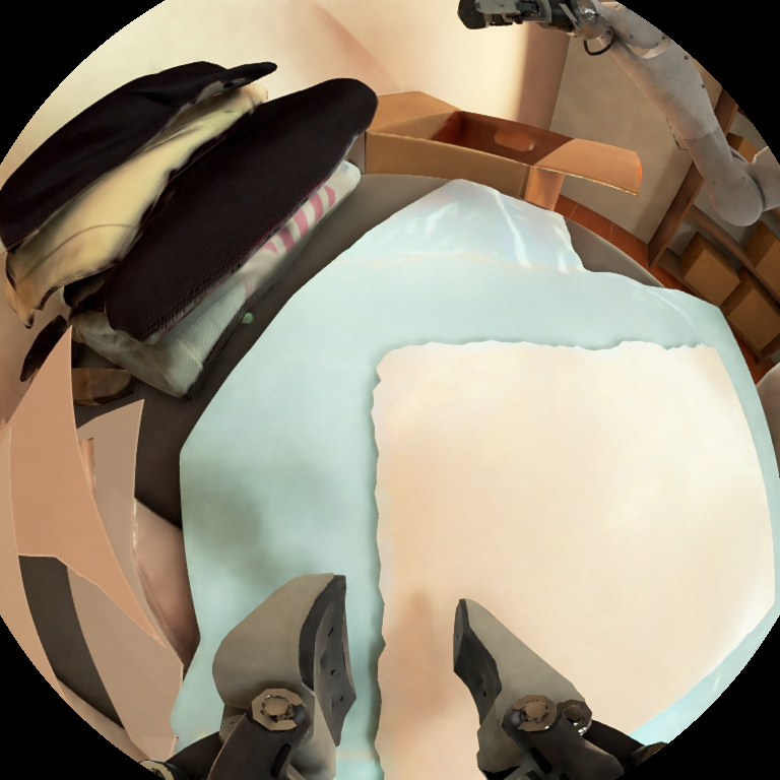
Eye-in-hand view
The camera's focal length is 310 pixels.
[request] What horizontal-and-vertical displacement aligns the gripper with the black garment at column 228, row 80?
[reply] 9.8cm left and 24.3cm up
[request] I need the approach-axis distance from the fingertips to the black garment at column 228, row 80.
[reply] 4.6cm
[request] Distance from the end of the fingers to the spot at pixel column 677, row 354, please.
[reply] 23.0cm
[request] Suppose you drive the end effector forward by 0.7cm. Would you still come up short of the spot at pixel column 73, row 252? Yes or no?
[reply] yes
